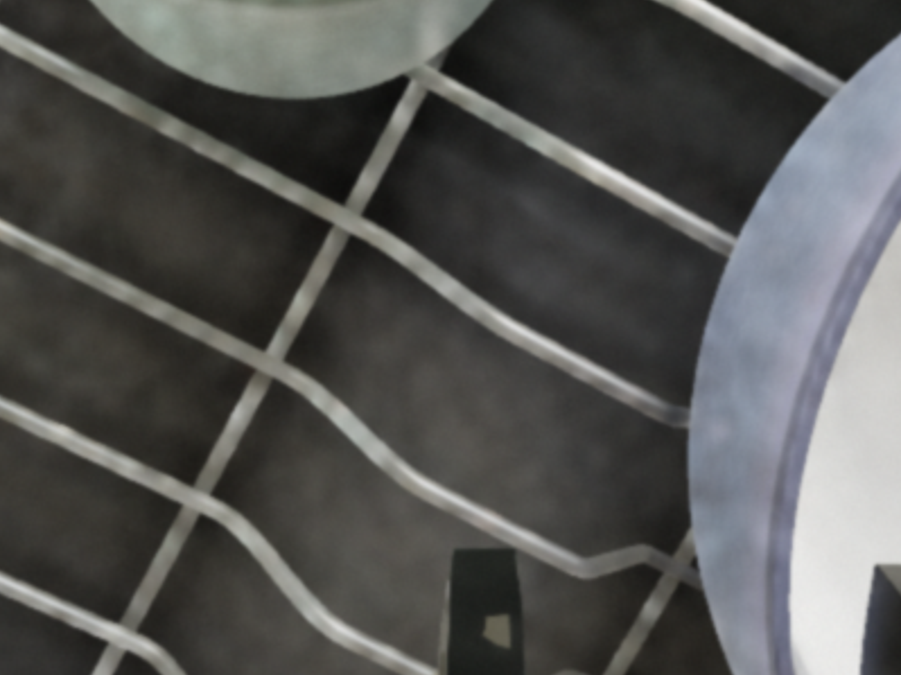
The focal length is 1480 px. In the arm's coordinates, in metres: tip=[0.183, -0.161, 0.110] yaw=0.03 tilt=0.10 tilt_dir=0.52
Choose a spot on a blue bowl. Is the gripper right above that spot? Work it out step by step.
Blue bowl: pixel (786, 319)
Going straight down, the gripper lands at: (515, 353)
Gap right in the picture: about 0.019 m
Gap up in the picture: about 0.031 m
Picture right, in the arm's axes = (cos(yaw), sin(yaw)) = (cos(0.03), sin(0.03)) = (1.000, 0.030)
Picture up, in the arm's axes = (-sin(yaw), cos(yaw)) = (-0.030, 1.000)
Move = gap right * picture right + gap up * picture up = 0.019 * (1.000, 0.030) + 0.031 * (-0.030, 1.000) = (0.018, 0.032) m
Goal = tip + move = (0.183, -0.161) + (0.018, 0.032) = (0.201, -0.129) m
Distance to move = sqrt(0.018^2 + 0.032^2) = 0.037 m
Lined up (within 0.02 m)? 0.037 >= 0.02, so no
